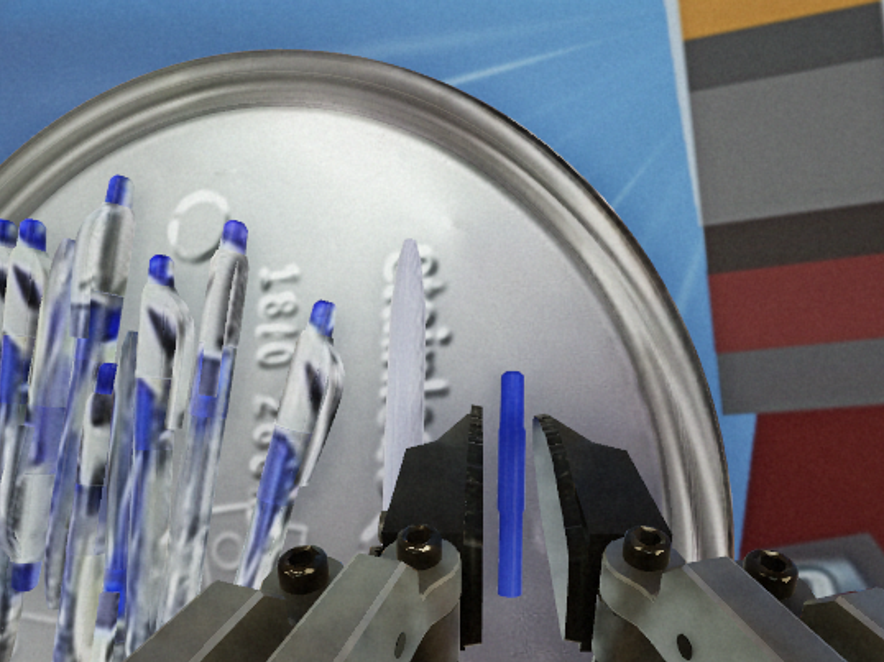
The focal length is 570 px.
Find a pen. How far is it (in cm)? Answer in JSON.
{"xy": [20, 317], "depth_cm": 16.5}
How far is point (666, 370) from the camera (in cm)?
13.2
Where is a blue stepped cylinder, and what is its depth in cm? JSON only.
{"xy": [508, 547], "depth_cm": 14.0}
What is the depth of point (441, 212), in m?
0.153
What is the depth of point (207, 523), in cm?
15.7
